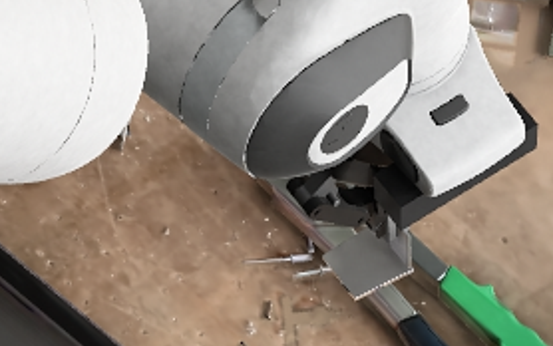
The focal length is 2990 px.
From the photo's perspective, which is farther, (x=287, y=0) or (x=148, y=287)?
(x=148, y=287)

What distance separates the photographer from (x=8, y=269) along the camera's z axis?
74.95 inches

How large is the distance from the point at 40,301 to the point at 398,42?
490mm

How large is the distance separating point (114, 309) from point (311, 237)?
134 millimetres

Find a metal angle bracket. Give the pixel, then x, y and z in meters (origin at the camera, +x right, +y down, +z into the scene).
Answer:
(353, 263), at (0.046, 0.054, 1.786)

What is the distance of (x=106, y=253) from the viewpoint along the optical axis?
1.937 meters

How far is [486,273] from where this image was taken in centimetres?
192.0

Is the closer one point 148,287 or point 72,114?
point 72,114

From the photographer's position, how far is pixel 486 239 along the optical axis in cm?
193.3

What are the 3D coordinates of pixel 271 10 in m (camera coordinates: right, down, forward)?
(-0.002, -0.079, 1.463)

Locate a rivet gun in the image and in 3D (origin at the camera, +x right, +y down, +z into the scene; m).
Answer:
(480, 297), at (0.129, 0.079, 1.884)

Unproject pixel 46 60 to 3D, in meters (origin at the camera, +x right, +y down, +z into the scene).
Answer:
(-0.094, -0.046, 1.222)

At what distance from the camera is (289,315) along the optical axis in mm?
1909

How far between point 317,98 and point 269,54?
32 millimetres

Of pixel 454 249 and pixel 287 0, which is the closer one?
pixel 287 0

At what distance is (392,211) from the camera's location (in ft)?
5.225

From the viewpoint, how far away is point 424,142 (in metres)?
1.564

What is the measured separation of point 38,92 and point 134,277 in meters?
0.712

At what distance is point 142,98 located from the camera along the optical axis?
1.997m
